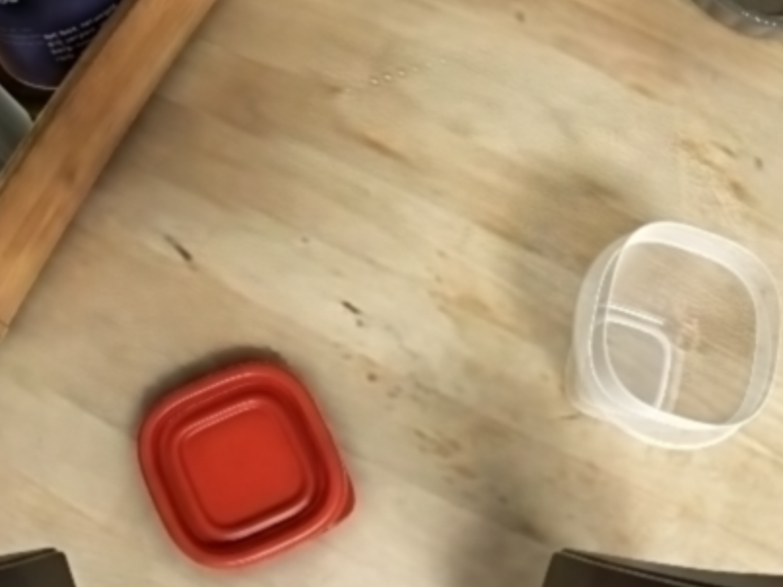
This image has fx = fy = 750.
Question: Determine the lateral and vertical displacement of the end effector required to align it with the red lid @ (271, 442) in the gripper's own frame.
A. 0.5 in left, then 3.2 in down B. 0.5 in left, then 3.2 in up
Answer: A

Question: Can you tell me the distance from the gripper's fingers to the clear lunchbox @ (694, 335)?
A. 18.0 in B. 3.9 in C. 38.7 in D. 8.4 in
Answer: D

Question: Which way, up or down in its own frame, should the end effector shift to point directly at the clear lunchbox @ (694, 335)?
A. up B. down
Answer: B

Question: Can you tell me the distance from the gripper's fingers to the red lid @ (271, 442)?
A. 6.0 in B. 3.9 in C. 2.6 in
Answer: A

